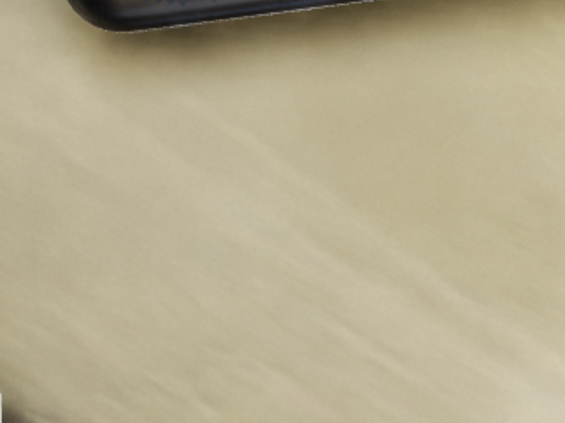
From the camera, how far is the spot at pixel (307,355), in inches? 7.5 in.
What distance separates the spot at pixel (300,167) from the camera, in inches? Maybe 7.9 in.
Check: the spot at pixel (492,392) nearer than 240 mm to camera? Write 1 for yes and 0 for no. 1
